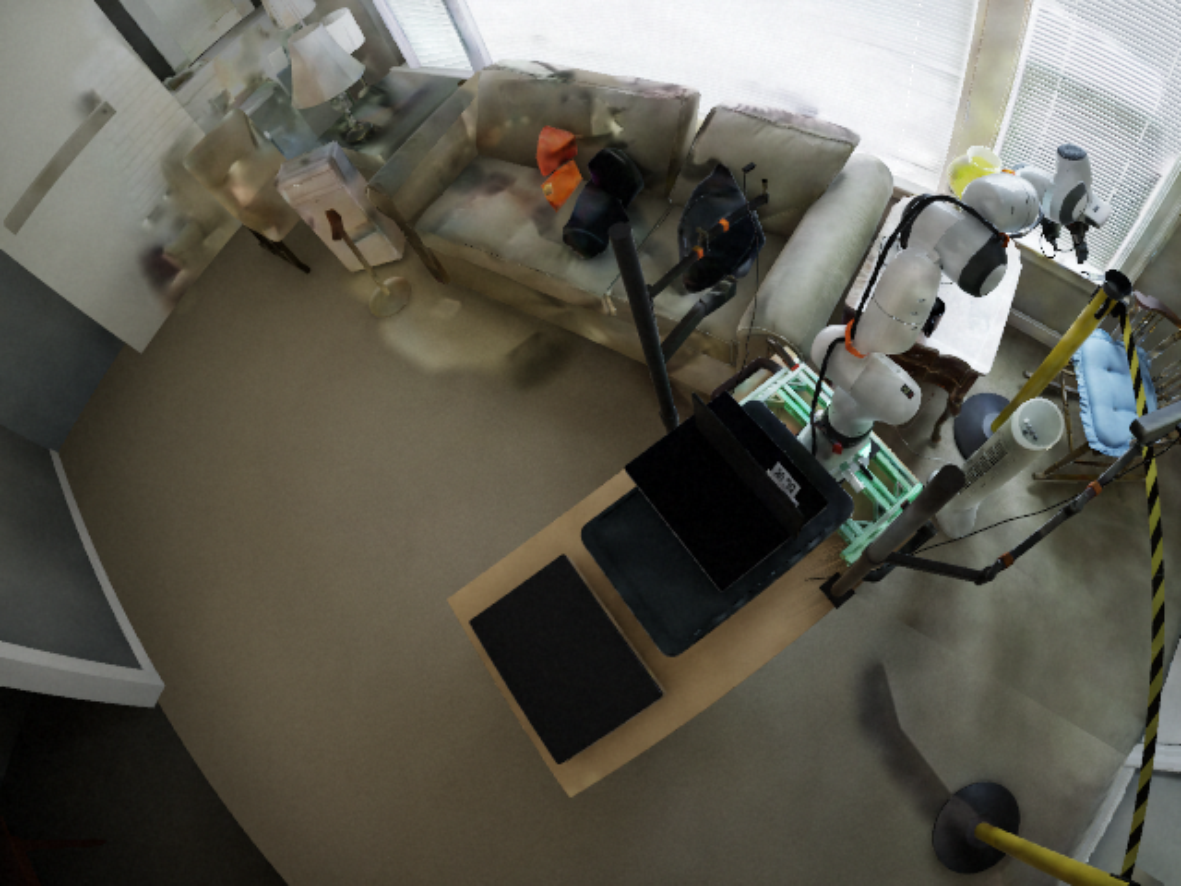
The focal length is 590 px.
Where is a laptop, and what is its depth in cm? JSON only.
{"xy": [727, 521], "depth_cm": 120.4}
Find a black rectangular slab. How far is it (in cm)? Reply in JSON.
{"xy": [584, 665], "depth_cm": 130.5}
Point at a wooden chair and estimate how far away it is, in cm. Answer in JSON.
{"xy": [1049, 475], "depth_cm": 183.4}
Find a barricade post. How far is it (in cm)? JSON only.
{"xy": [969, 846], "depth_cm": 141.6}
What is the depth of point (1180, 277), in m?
1.307
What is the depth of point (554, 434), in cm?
246.2
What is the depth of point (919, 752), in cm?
165.8
